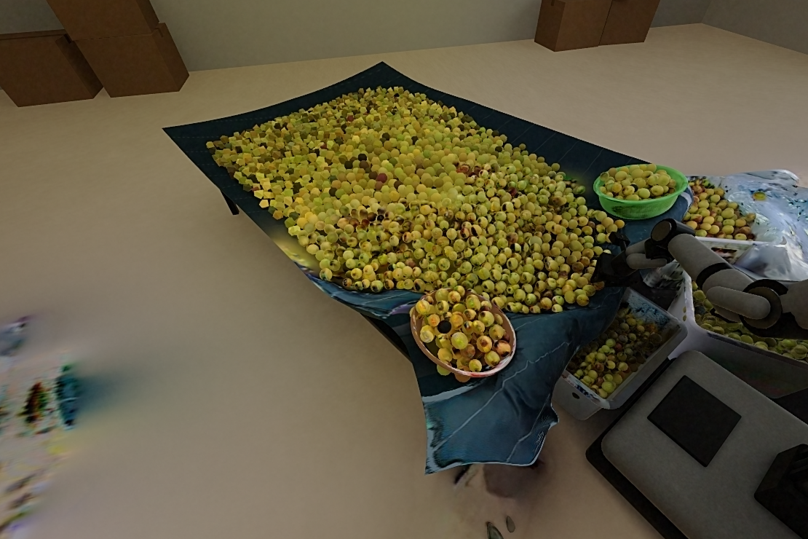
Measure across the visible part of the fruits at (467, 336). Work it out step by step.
Physical span: about 21.3 cm
Opposite edges: (435, 293), (489, 365)
Span in pixels = sqrt((489 - 435)^2 + (365 - 293)^2) = 90 px
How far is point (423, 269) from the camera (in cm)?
101.1
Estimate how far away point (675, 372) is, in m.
1.01
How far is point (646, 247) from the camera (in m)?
0.83
